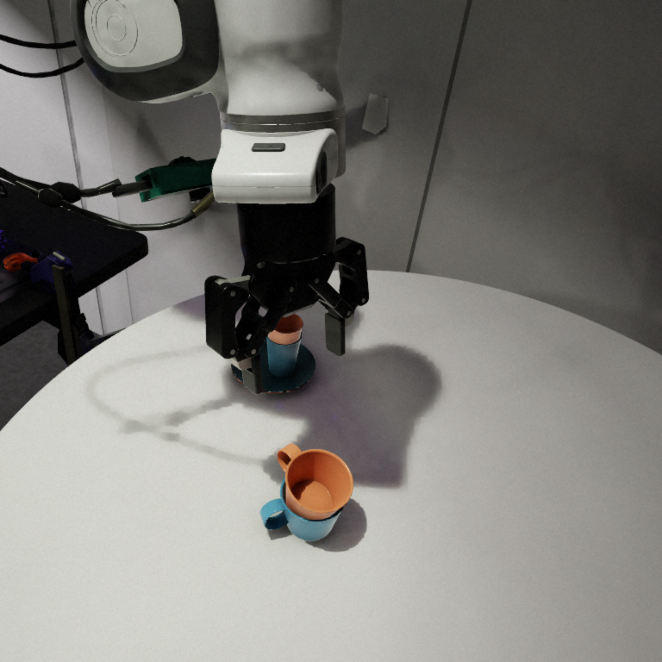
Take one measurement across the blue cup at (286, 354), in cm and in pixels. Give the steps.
True size ~ 3.3 cm
Edges: (268, 356), (297, 354)
Size in the image = sqrt((297 - 268)**2 + (356 - 354)**2) = 29 px
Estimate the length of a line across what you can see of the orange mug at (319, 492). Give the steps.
True size ~ 5.9 cm
Edges: (311, 449), (324, 518)
Size in the image = sqrt((324 - 311)**2 + (518 - 449)**2) = 70 px
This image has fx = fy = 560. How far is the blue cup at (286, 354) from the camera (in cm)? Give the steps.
Depth = focal length * true size / size in the image = 560 * 3.3 / 29 = 63.7 cm
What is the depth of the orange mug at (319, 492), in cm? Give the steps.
Depth = focal length * true size / size in the image = 560 * 5.9 / 70 = 47.2 cm
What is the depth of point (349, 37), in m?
1.169
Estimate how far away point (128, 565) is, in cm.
46.4
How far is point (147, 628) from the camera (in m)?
0.426
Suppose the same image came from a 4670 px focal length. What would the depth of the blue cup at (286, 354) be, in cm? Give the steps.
Depth = focal length * true size / size in the image = 4670 * 3.3 / 29 = 531.4 cm
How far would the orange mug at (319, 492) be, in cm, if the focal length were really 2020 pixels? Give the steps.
Depth = focal length * true size / size in the image = 2020 * 5.9 / 70 = 170.3 cm
